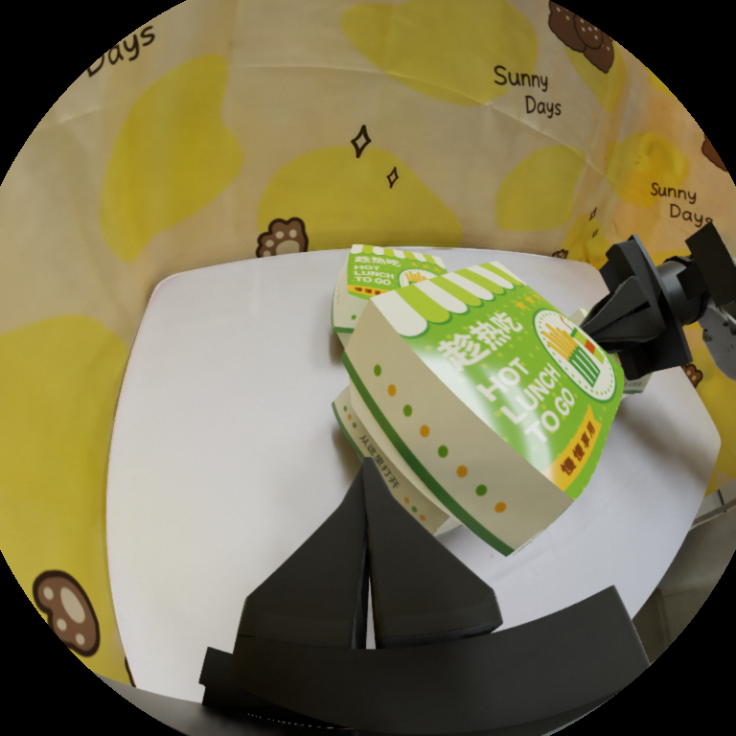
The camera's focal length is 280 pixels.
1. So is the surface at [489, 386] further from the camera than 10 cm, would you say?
no
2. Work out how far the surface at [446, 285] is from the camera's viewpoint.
12.0 cm
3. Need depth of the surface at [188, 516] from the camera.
16.4 cm
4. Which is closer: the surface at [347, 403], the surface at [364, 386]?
the surface at [364, 386]
